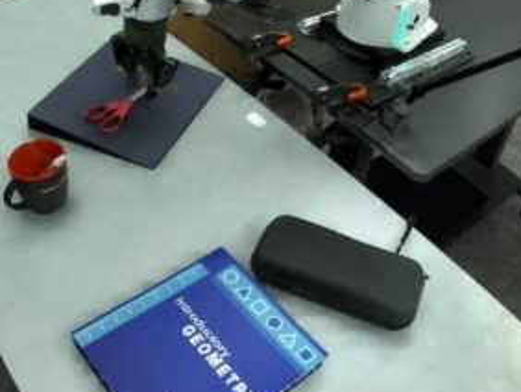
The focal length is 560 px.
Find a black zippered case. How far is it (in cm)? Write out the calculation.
Position in the image: (329, 259)
Edge pixels: (268, 223), (424, 281)
Apparent size = sqrt((424 - 268)^2 + (281 - 223)^2) = 166 px
Real size ≈ 22.7 cm
Distance = focal length * real size / apparent size = 560 * 22.7 / 166 = 76.6 cm
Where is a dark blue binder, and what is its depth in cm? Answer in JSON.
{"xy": [157, 134], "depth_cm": 96.8}
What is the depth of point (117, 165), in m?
0.923
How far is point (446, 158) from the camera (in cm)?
86.2
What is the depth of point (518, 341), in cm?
69.2
